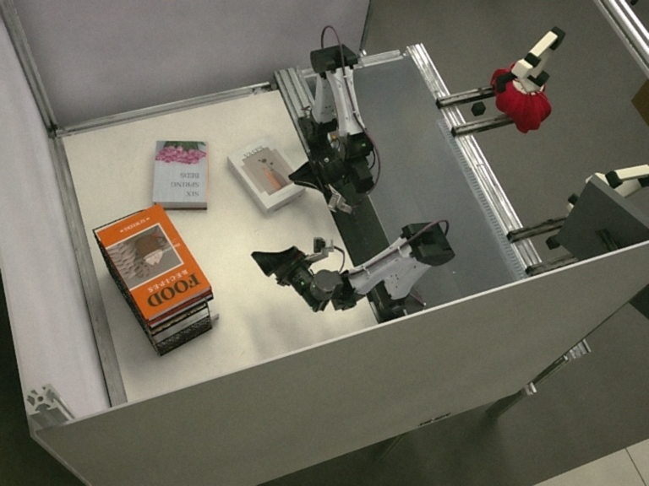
Is distance camera to the black wire shelf at [177, 344] smaller than 3 m? Answer in JSON.
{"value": true}
camera to the white book at [269, 175] distance pls
[m] Answer in JSON.
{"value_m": 2.16}
What depth does the camera see the spot at [73, 335] at, in m? Answer in JSON.
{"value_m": 1.52}
Along the viewing direction, how far away is the spot at [384, 444], in m? Answer in JSON.
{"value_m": 2.42}
